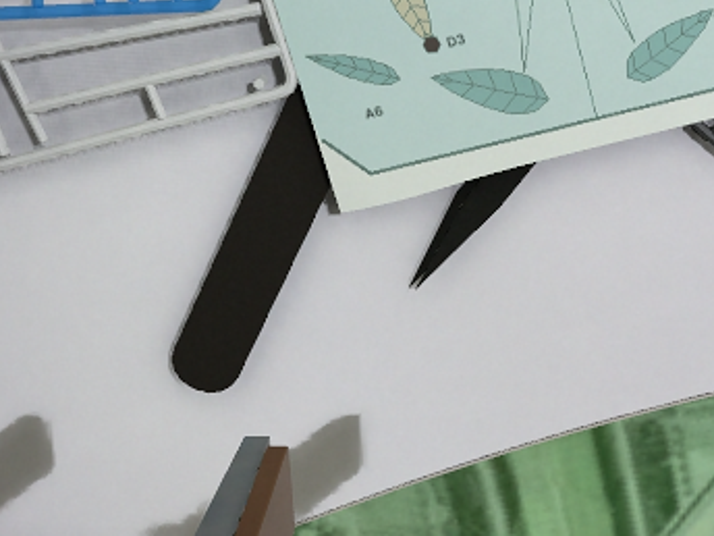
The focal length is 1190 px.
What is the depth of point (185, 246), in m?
0.315
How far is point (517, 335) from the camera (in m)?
0.324
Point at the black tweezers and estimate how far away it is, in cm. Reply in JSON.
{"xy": [476, 204], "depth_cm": 30.7}
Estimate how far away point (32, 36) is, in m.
0.295
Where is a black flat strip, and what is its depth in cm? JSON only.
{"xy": [231, 327], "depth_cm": 32.0}
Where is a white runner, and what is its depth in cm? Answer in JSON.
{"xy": [123, 134], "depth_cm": 29.7}
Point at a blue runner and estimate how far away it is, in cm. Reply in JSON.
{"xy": [90, 7], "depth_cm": 28.2}
